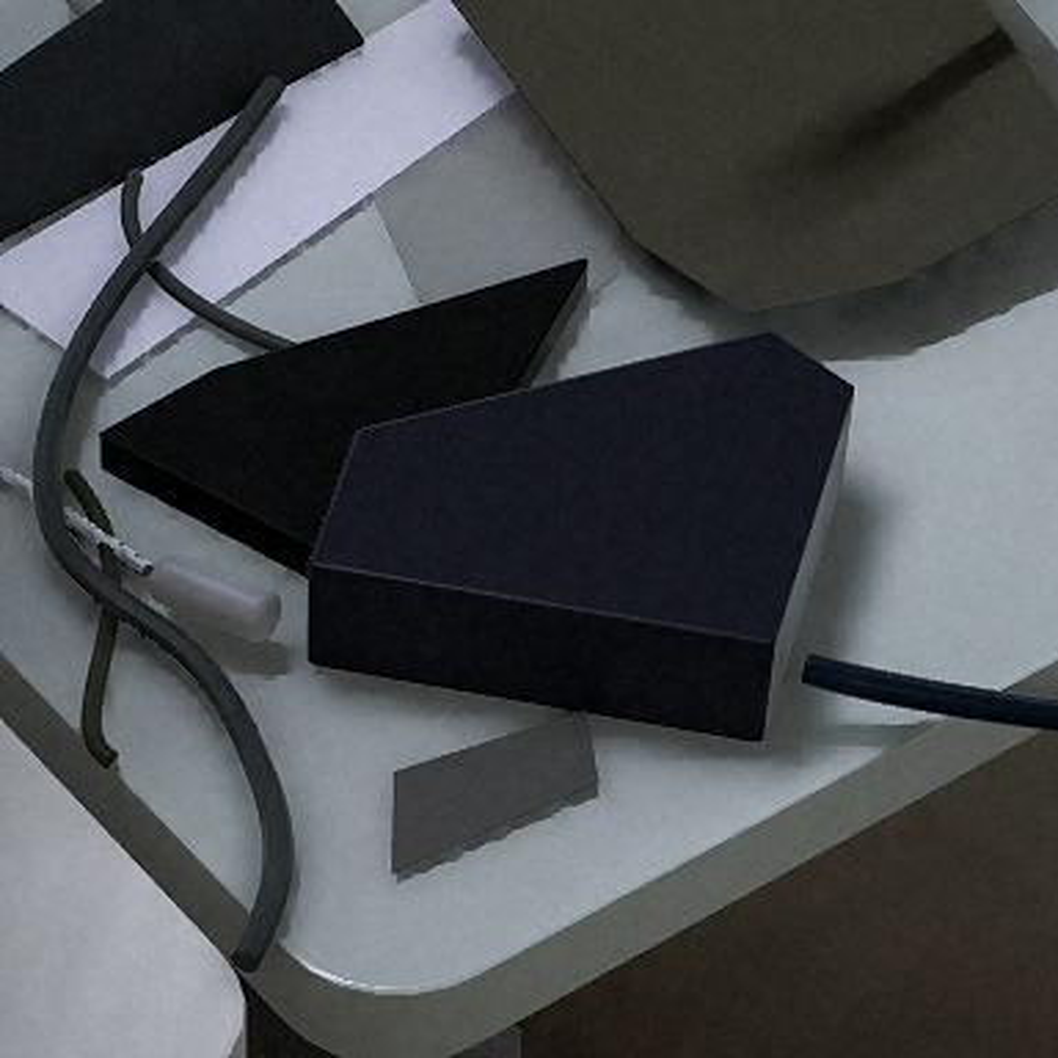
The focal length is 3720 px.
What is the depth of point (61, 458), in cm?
95.3
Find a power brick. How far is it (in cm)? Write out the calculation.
Pixel: (651, 593)
Opposite edges: (344, 464), (823, 547)
Size in the image = √((823 − 344)² + (547 − 464)²) = 486 px
Real size ≈ 11.9 cm
Distance = focal length × real size ÷ size in the image = 3720 × 11.9 ÷ 486 = 91.1 cm
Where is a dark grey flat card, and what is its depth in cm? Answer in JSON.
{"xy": [519, 761], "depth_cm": 87.9}
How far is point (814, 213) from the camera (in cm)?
102.4
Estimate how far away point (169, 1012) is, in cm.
81.4
